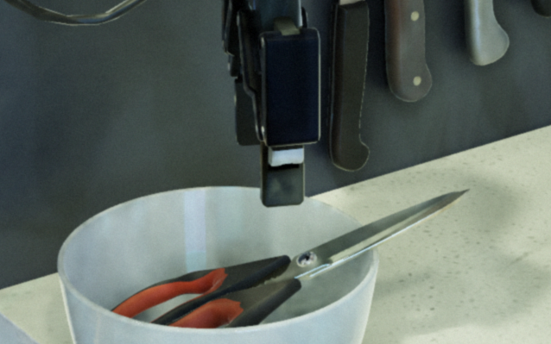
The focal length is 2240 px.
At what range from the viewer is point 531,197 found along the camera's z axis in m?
1.45

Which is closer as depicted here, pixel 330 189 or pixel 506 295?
pixel 506 295

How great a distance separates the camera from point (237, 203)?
4.265ft

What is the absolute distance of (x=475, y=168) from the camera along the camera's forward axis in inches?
58.52

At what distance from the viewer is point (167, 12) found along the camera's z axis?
133.6cm

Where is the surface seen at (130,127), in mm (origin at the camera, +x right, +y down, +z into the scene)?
(-87, -27, 1349)

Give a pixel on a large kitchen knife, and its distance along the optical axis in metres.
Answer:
[477, 15], 1.453 metres

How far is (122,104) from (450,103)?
26.0cm

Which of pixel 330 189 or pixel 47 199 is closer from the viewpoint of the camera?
pixel 47 199

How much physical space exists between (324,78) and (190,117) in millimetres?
101

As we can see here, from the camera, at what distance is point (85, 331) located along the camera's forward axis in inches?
46.49

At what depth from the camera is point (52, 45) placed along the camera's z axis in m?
1.30

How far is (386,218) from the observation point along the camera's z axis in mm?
1233

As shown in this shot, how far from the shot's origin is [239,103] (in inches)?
48.10

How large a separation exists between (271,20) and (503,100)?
17.04 inches

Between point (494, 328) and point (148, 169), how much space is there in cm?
23.8

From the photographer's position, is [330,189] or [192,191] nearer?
[192,191]

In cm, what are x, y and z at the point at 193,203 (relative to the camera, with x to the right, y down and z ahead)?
(-4.8, 1.9, 129.9)
